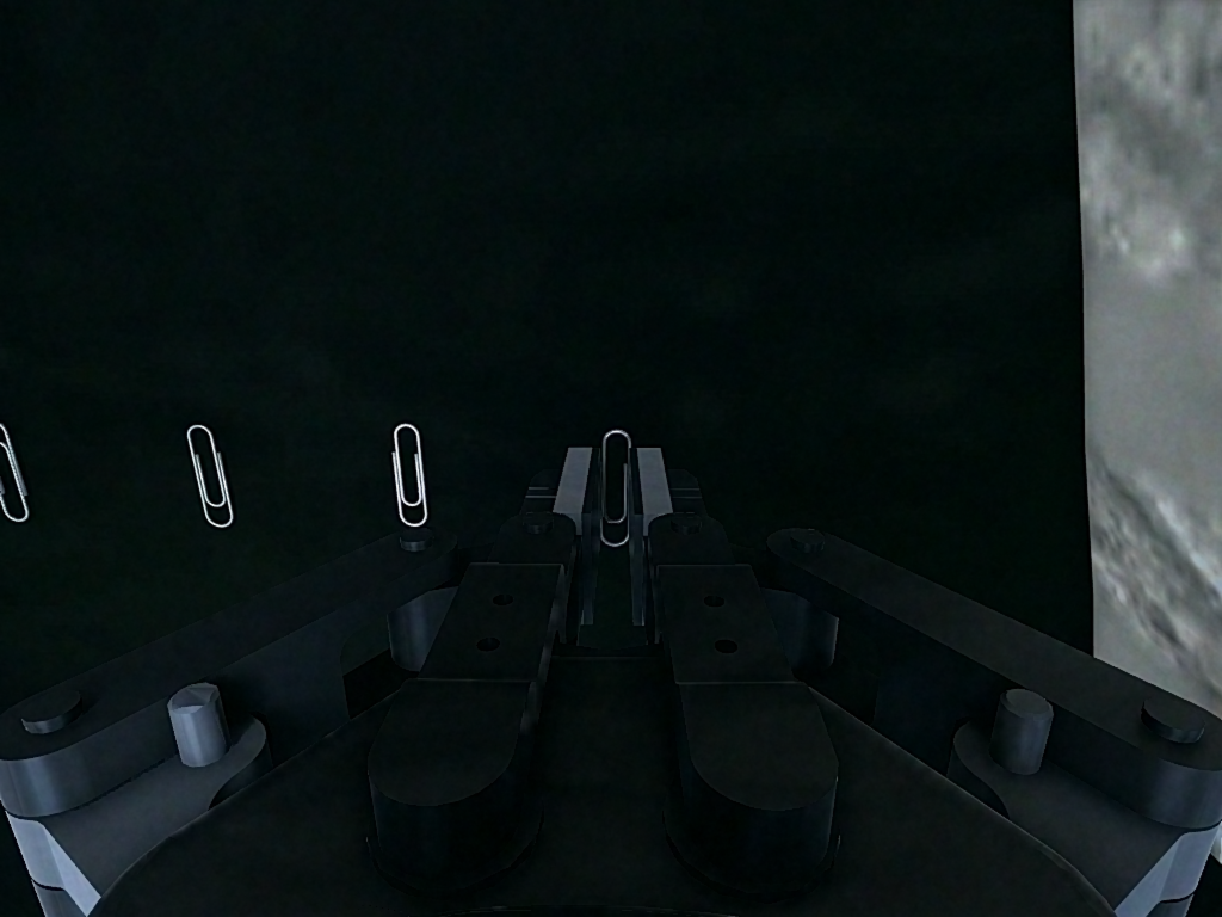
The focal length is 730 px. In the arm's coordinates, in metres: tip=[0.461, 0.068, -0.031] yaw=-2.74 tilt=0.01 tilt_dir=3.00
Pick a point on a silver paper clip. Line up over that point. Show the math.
Silver paper clip: at (205, 497)
Going straight down, the gripper lands at: (614, 453)
Gap right in the picture: about -0.104 m
Gap up in the picture: about -0.011 m
Picture right, in the arm's axes = (cos(yaw), sin(yaw)) = (cos(-2.74), sin(-2.74)) = (-0.920, -0.391)
Picture up, in the arm's axes = (-sin(yaw), cos(yaw)) = (0.391, -0.920)
Move = gap right * picture right + gap up * picture up = -0.104 * (-0.920, -0.391) + (-0.011) * (0.391, -0.920) = (0.091, 0.051) m
New position = tip + move = (0.461, 0.068) + (0.091, 0.051) = (0.552, 0.119) m
Distance to move = sqrt(0.091^2 + 0.051^2) = 0.104 m
Lined up before moving (within 0.02 m)? 0.104 >= 0.02, so no
